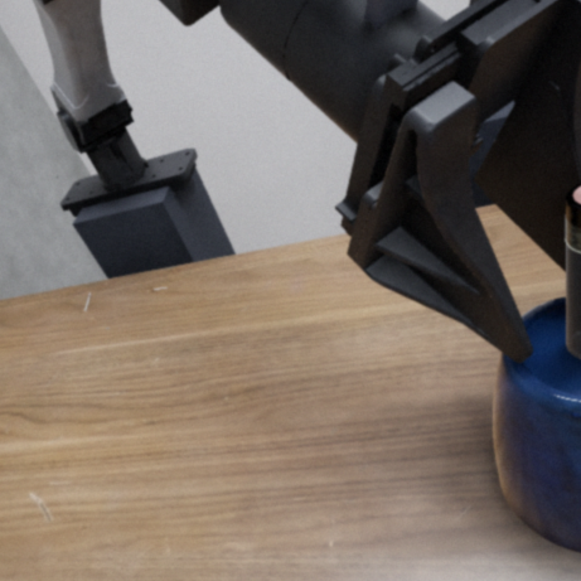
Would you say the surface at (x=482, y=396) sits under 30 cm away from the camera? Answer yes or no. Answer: no
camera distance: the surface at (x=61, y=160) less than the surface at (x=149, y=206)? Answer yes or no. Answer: no
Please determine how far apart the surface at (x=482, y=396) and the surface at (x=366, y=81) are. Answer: 22.6 cm
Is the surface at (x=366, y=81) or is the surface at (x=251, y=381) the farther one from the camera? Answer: the surface at (x=251, y=381)
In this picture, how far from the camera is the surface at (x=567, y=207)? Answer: 20.6 cm
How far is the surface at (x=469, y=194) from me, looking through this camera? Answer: 21.0 cm
